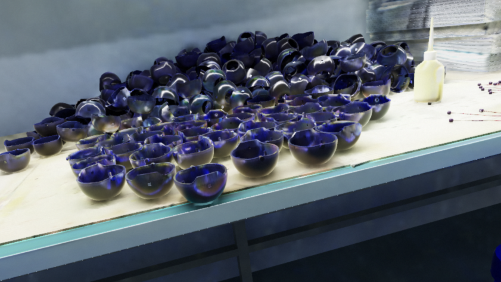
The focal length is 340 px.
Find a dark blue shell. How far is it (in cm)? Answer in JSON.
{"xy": [323, 142], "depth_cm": 50.7}
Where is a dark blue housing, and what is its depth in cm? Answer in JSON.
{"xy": [158, 179], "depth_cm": 43.5}
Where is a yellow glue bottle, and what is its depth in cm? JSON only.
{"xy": [423, 87], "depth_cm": 68.2}
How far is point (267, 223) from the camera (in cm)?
135.8
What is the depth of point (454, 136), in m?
0.504
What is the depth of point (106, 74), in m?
0.932
